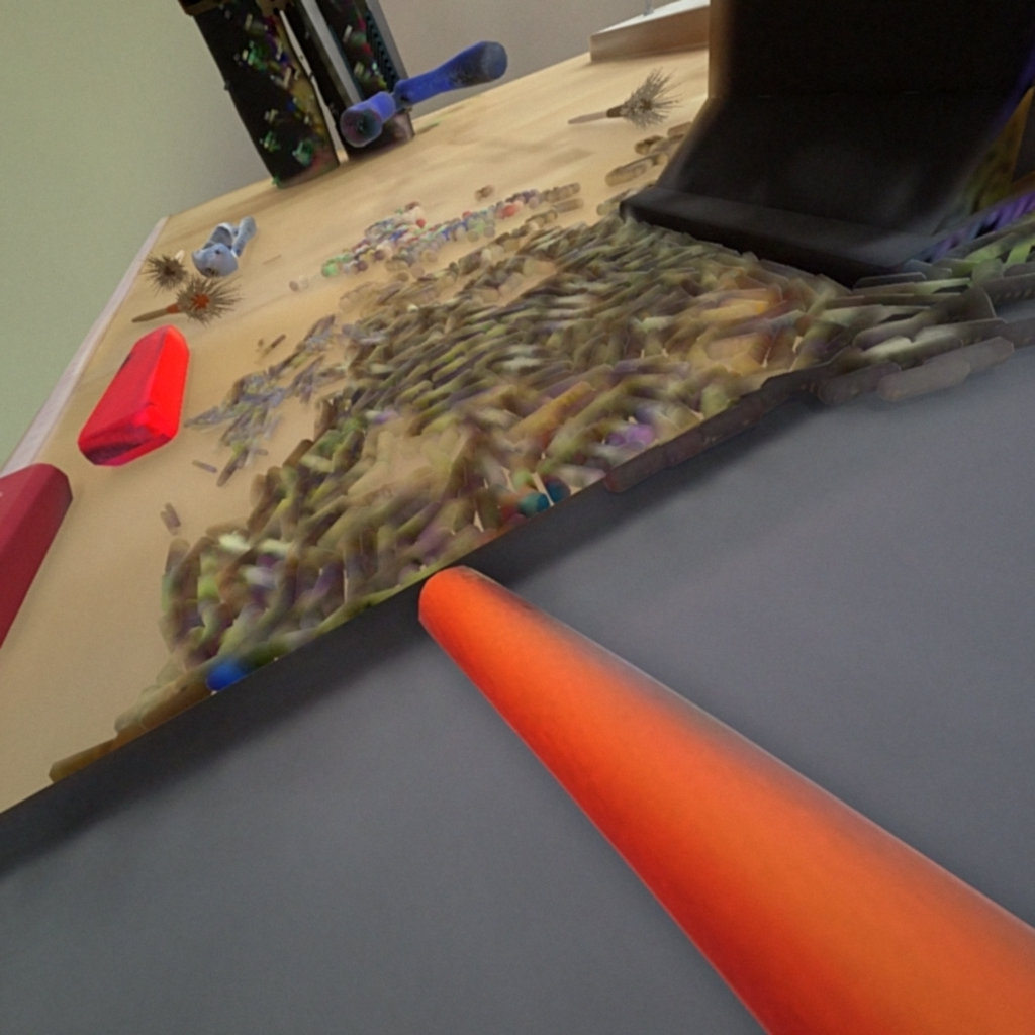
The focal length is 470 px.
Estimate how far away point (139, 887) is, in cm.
5.1
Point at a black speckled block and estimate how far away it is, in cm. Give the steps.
Location: (243, 61)
Opposite edges: (234, 106), (307, 72)
Size in pixels = √((307 - 234)² + (106 - 72)²) = 81 px
True size ≈ 6.2 cm
Depth = focal length · true size / size in pixels = 470 · 6.2 / 81 = 36.0 cm
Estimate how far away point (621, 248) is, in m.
0.126
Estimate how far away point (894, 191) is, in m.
0.090
